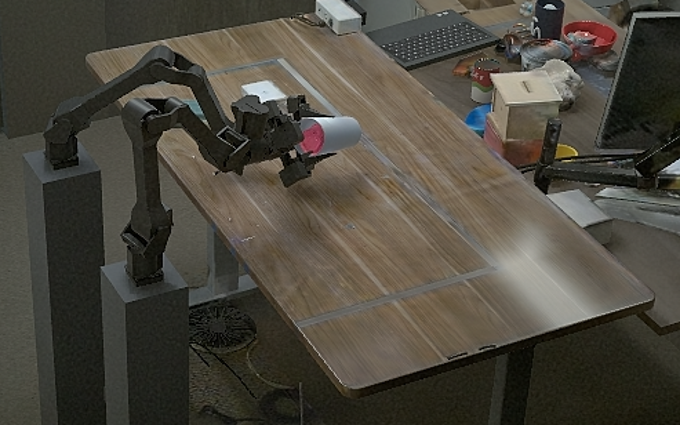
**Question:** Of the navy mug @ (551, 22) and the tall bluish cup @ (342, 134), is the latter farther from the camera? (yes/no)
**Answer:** No

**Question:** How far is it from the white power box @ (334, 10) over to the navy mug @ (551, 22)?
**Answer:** 0.61 meters

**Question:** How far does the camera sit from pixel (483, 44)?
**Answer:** 4.49 meters

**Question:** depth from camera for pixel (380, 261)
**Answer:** 3.46 meters

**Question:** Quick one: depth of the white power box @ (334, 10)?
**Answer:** 4.36 meters

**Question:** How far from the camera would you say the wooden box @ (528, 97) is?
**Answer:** 3.89 meters

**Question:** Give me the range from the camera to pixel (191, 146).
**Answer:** 3.82 meters

